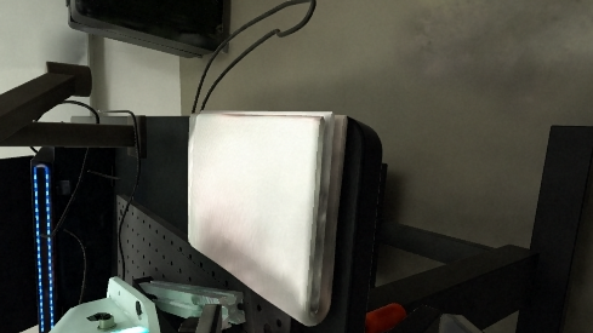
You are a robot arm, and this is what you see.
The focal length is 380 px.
**Question:** Next, the distance between the surface at (x=278, y=136) and the folded white cloth seen at (x=273, y=213). (in m)
**Answer:** 0.050

**Question:** What's the camera depth reading for the folded white cloth seen at (x=273, y=213)? (in m)
**Answer:** 0.244

**Question:** How much is the distance from the surface at (x=58, y=265) to the surface at (x=300, y=116)? (in m)
**Answer:** 0.637

**Question:** What's the camera depth reading for the surface at (x=300, y=116)? (in m)
**Answer:** 0.224

**Question:** please estimate depth for the surface at (x=277, y=228)
(in m)
**Answer:** 0.242

**Question:** Give me the difference in range between the surface at (x=255, y=84) and the surface at (x=551, y=133), the first being farther. (in m)
**Answer:** 0.874

**Question:** Please estimate how far the surface at (x=255, y=84) lies from the surface at (x=385, y=79). (in m)
**Answer:** 0.662

**Question:** Would you say the surface at (x=385, y=79) sits under 2 m away from the camera?
**Answer:** Yes

